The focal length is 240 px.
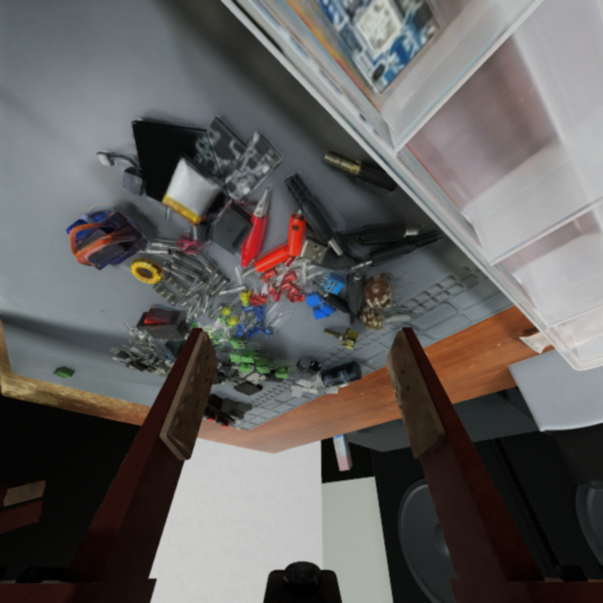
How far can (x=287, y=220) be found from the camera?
0.449ft

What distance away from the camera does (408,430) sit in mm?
87

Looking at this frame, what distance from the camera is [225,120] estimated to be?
104mm

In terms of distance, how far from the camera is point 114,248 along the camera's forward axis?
131mm

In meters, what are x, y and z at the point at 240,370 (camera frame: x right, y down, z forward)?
(-0.062, 0.071, 0.250)

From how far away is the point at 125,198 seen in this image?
130 mm

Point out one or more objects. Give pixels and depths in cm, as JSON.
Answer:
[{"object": "rocker switch", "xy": [171, 325], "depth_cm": 18.7}, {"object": "mottled grey rectangle", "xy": [265, 160], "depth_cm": 11.4}, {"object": "yellow toroid inductor", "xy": [138, 265], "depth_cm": 15.5}, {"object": "black audio jack plug", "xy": [377, 178], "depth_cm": 11.4}, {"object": "dark blue electronic component", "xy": [101, 245], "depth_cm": 12.6}]

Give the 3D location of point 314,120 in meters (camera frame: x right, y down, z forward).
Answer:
(0.005, -0.077, 0.104)

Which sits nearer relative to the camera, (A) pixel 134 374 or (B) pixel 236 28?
(B) pixel 236 28

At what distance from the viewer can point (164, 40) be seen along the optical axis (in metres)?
0.088

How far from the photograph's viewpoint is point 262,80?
95 mm

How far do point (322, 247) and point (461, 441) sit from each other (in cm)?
10.7

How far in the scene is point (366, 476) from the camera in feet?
3.439

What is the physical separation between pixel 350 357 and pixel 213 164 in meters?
0.197

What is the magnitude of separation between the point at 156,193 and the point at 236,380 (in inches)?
7.96

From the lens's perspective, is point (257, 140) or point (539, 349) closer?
point (257, 140)

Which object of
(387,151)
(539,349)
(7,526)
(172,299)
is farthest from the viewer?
(7,526)
